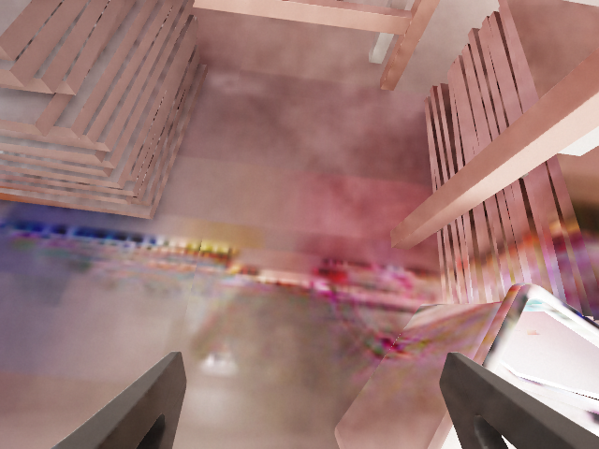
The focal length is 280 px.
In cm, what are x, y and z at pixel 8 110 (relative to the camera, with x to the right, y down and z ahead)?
(-33.3, -13.0, 29.7)

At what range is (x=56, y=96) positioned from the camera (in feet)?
1.036

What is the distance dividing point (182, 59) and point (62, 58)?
0.349m

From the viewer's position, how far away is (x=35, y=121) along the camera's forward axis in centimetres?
29.6

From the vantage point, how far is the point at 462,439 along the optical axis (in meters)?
0.076

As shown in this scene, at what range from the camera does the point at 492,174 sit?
0.359 meters

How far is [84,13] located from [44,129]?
0.489ft

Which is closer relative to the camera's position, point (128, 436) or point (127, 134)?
point (128, 436)

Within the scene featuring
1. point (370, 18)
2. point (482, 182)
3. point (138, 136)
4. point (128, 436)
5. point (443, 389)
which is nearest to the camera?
point (128, 436)

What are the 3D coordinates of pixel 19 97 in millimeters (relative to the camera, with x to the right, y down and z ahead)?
(-330, -149, 305)

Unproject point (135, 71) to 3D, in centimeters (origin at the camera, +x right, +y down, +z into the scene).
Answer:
(-25.9, -24.0, 41.9)

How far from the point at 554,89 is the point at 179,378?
1.294ft

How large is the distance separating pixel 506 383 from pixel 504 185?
392mm

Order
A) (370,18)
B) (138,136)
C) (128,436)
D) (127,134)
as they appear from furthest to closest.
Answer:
(370,18) → (138,136) → (127,134) → (128,436)

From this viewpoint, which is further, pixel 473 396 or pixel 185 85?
pixel 185 85

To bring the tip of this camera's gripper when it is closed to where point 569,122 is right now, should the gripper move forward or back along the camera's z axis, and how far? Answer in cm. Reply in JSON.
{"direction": "forward", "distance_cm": 19.4}

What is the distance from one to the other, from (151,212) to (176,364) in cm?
54.7

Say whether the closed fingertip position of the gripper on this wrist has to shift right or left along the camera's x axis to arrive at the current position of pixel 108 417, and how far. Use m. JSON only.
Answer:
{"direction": "left", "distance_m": 0.041}

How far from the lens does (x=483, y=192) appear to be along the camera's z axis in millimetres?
397

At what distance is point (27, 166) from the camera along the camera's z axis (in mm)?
422

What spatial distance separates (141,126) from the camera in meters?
0.478

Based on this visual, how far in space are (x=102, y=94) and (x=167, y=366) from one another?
1.436ft

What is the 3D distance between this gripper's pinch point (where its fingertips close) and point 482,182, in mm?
387

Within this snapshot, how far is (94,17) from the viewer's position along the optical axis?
13.17 inches

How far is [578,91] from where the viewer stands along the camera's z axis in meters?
0.263

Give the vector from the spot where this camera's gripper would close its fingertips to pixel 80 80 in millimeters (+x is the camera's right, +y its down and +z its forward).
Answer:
(-271, -217, 236)

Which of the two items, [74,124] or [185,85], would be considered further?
[185,85]
